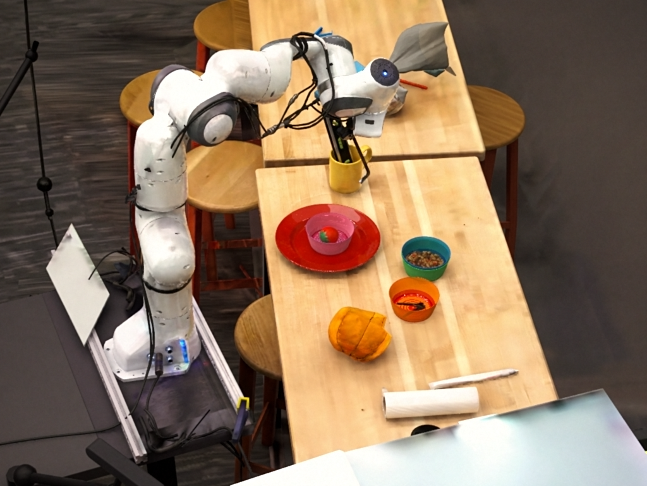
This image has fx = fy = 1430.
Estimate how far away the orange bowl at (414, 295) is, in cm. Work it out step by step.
Actual span ≈ 11.2 cm
Edge pixels: (390, 299), (438, 299)
Span in the image = 438 − 390 = 48 px
Depth = focal length × actual span ÷ span in the image = 1430 × 11.2 ÷ 48 = 333.7 cm
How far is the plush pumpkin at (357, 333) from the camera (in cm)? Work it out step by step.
Actual span ≈ 14.1 cm
Edge pixels: (328, 326), (389, 342)
Span in the image = √((389 − 328)² + (342 − 326)²) = 63 px
Depth = focal length × actual span ÷ span in the image = 1430 × 14.1 ÷ 63 = 320.0 cm
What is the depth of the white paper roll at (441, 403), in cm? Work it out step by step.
Actual span ≈ 20.8 cm
Edge pixels: (382, 403), (478, 403)
Span in the image = 478 − 382 = 96 px
Depth = focal length × actual span ÷ span in the image = 1430 × 20.8 ÷ 96 = 309.8 cm
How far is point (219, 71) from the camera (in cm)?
292.8
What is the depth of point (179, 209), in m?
3.10
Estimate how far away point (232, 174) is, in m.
4.25
